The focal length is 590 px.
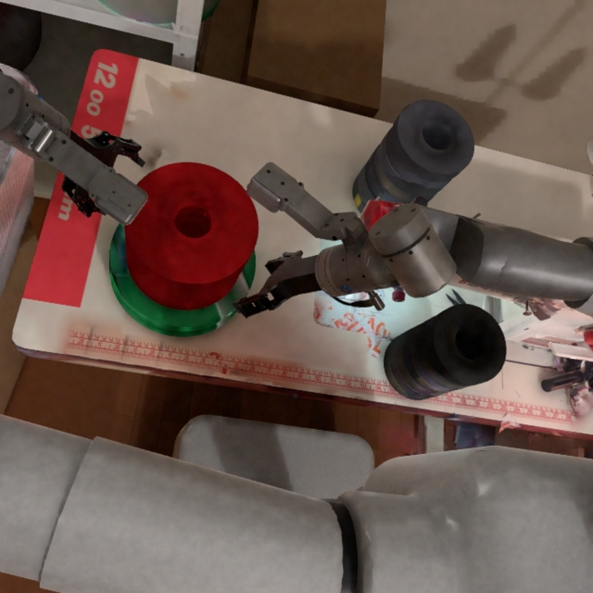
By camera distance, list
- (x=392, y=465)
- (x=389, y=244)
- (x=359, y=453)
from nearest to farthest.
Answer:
(x=392, y=465) → (x=389, y=244) → (x=359, y=453)

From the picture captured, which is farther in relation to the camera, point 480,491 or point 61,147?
point 61,147

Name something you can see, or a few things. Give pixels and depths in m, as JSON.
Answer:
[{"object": "red tape roll", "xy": [188, 253], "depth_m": 0.745}, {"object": "grey tape roll", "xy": [409, 162], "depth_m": 0.866}, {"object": "black tape roll", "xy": [460, 349], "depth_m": 0.890}]

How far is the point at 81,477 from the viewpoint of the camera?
33.4 centimetres

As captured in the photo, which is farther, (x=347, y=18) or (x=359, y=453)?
(x=359, y=453)

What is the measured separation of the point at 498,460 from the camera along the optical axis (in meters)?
0.385

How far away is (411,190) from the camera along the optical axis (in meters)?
0.916

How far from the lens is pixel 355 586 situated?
35.3 cm

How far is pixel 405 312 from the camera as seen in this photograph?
3.298 feet

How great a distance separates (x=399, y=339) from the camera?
932 millimetres

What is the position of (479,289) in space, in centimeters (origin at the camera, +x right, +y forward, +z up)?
(26.8, 86.6, 1.0)

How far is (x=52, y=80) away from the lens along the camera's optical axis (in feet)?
4.564

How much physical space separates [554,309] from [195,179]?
55.0cm

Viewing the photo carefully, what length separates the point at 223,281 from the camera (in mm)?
759

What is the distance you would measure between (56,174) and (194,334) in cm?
102.6

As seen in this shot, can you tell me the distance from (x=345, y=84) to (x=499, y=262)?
2.238ft

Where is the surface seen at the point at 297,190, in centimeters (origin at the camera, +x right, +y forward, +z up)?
(0.1, 63.1, 11.3)

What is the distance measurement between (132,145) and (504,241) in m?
0.457
